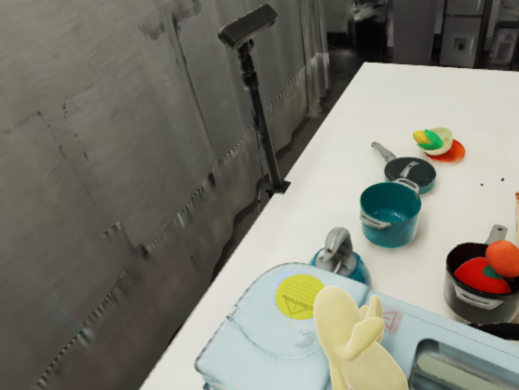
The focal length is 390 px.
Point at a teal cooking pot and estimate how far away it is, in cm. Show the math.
Pixel: (391, 208)
Opposite edges: (390, 181), (390, 248)
Size in the image = 248 - 181 = 67 px
Real size ~ 13.5 cm
Depth = focal length * real size / size in the image = 390 * 13.5 / 67 = 78.6 cm
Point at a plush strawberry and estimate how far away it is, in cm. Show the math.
Pixel: (507, 251)
Opposite edges: (493, 270), (517, 247)
Size in the image = sqrt((517 - 493)**2 + (270 - 247)**2) = 33 px
Real size ~ 4.9 cm
Depth = focal length * real size / size in the image = 390 * 4.9 / 33 = 57.9 cm
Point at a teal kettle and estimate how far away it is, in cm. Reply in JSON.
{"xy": [362, 271], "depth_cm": 66.3}
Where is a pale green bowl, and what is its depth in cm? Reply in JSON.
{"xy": [445, 133], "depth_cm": 96.5}
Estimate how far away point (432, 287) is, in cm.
68.8
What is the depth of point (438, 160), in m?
0.950
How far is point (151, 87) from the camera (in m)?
1.198
